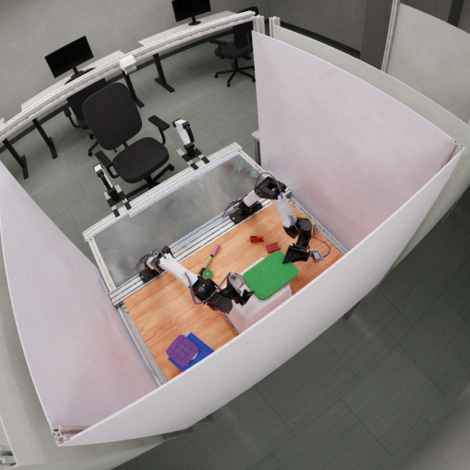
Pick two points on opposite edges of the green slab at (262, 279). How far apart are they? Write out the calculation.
Actual size ≈ 19.8 cm
Opposite edges: (250, 289), (284, 264)
Apparent size = √((284 - 250)² + (289 - 264)²) = 42 px
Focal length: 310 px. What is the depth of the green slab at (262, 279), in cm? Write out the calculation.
Depth = focal length × actual size / apparent size = 310 × 19.8 / 42 = 146.1 cm
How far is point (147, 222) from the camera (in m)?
1.82
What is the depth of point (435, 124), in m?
0.88
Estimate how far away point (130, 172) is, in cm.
249.6
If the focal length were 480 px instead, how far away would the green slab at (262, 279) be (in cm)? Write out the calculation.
Depth = focal length × actual size / apparent size = 480 × 19.8 / 42 = 226.3 cm
